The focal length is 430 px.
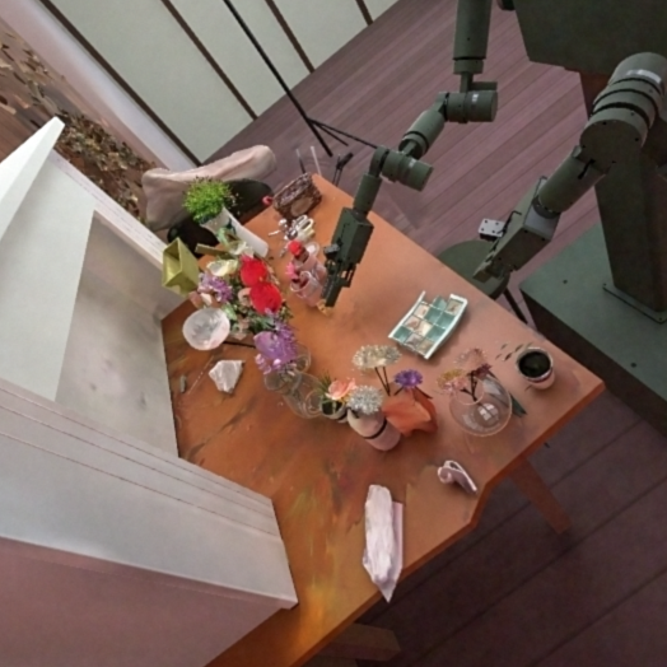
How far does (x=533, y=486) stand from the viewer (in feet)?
3.248

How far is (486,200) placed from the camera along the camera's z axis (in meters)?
2.028

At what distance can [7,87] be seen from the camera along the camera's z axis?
179.5 centimetres

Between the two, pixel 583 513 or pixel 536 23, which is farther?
pixel 583 513

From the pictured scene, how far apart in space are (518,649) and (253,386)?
941mm

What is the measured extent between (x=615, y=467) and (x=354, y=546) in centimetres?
89.8

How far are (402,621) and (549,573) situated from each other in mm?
441

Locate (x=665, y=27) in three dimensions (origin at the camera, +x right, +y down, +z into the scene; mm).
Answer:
(430, -403, 502)

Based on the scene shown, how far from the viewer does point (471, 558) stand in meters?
1.360

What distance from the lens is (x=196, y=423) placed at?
1163mm

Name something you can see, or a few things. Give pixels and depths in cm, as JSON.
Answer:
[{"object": "orange pot", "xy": [413, 409], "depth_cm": 73.2}, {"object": "pink ribbed vase", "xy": [378, 433], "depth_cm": 77.7}, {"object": "clear glass globe vase", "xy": [481, 406], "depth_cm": 69.0}, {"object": "light blue tray", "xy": [437, 331], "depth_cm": 89.9}]

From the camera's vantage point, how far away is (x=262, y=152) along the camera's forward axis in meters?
1.917

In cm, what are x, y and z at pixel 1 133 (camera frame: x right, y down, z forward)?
(-122.1, -76.6, 151.7)

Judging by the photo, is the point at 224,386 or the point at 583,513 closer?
the point at 224,386

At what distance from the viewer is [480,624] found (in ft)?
4.189

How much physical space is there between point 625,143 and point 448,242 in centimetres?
167.3

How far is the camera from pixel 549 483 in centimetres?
133.8
